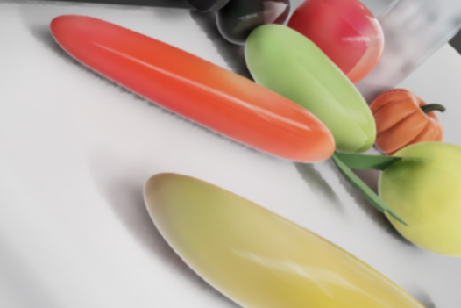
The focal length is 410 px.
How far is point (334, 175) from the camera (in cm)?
26.1
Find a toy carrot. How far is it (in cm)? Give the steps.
Location: (251, 104)
Opposite edges: (224, 135), (250, 80)
Size in the image = √((250 - 224)² + (135 - 80)²) = 61 px
Actual size ≈ 3.0 cm
Distance from the camera = focal length × actual size / size in the image = 410 × 3.0 / 61 = 20.2 cm
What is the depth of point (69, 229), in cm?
13.4
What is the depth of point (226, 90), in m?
0.189
